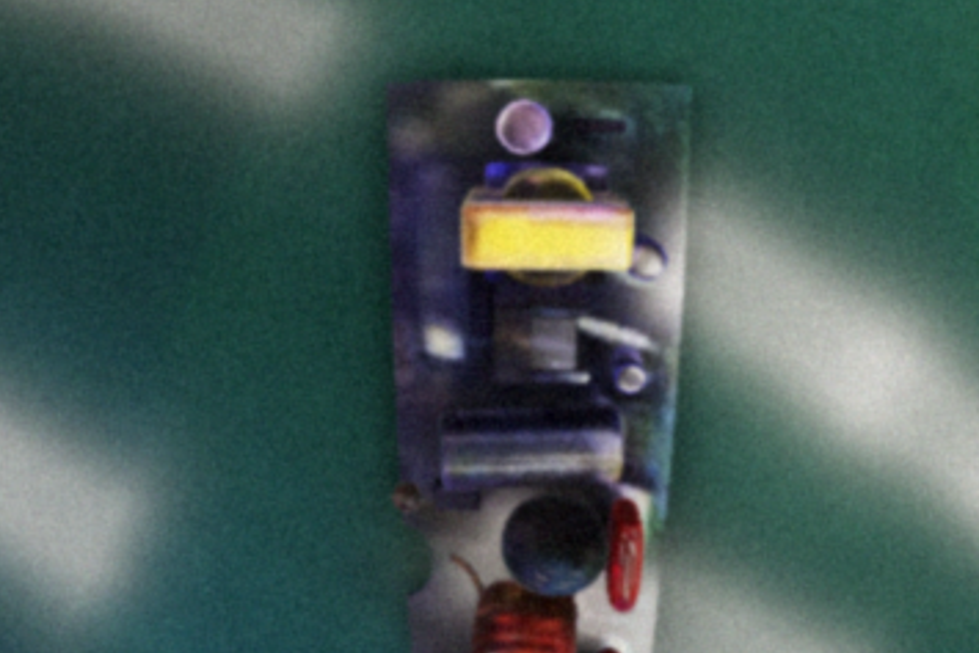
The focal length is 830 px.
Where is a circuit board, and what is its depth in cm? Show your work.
Pixel: (486, 367)
Edge pixels: (400, 462), (670, 462)
Size in pixels = 670 - 400 = 270 px
Actual size ≈ 6.1 cm
Depth = focal length × actual size / size in pixels = 830 × 6.1 / 270 = 18.8 cm
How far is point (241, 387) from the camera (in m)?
0.19
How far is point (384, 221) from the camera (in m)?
0.17
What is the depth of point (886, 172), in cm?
16.4
